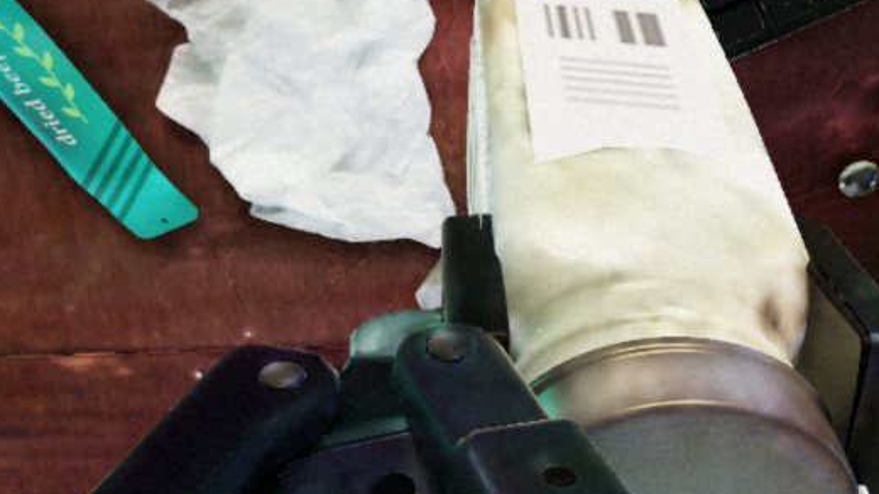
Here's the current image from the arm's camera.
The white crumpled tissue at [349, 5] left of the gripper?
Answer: yep
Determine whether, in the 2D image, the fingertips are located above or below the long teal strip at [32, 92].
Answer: below
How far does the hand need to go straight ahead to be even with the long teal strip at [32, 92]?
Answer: around 0.289 m
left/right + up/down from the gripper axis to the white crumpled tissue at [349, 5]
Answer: left by 0.058 m and down by 0.026 m
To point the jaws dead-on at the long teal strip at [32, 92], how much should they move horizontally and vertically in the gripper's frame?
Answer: left by 0.189 m and down by 0.062 m
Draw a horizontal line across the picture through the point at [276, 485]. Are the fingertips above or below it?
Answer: above
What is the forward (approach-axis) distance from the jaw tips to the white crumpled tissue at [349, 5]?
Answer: around 0.288 m
